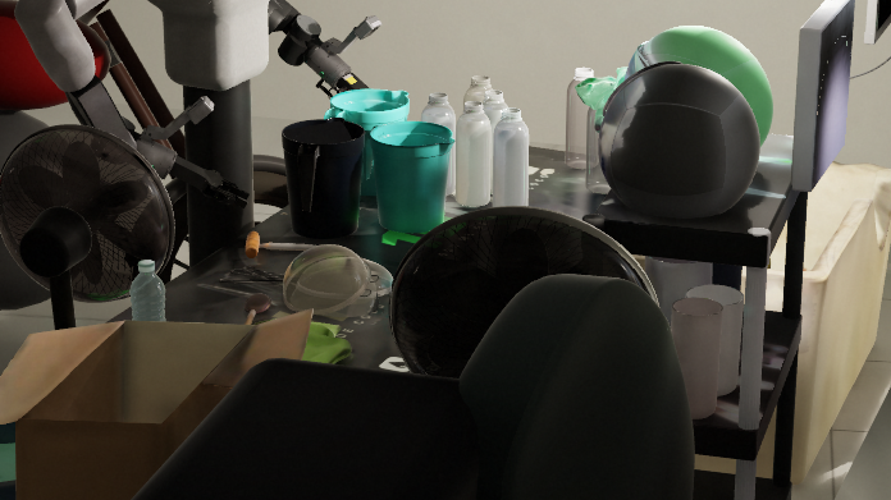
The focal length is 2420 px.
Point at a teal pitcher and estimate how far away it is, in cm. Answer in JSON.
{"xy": [401, 151], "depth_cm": 444.4}
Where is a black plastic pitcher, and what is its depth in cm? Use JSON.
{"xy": [329, 168], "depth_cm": 442.2}
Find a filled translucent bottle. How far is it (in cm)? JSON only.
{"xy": [470, 146], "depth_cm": 461.1}
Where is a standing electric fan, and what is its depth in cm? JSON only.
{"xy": [99, 237], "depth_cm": 413.8}
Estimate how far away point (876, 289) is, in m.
5.562
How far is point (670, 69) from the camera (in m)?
4.117
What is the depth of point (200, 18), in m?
4.510
